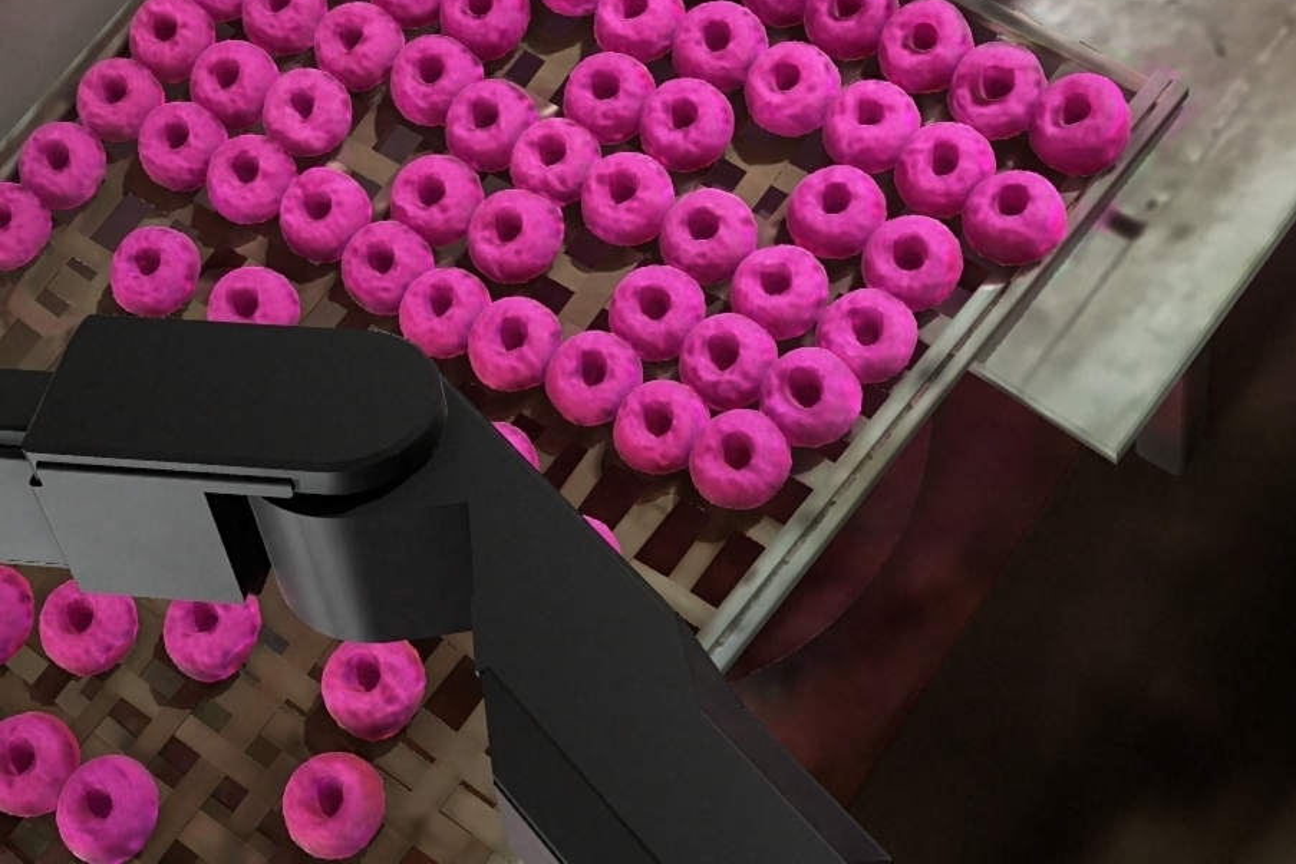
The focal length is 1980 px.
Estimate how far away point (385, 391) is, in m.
0.810
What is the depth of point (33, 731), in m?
1.117
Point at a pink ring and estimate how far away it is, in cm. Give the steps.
Pixel: (119, 804)
Edge pixels: (57, 809), (157, 809)
Size in the image = 157 - 57 = 100 px
Real size ≈ 5.4 cm
Depth = focal length × real size / size in the image = 1980 × 5.4 / 100 = 106.9 cm
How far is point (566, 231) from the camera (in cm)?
120.4
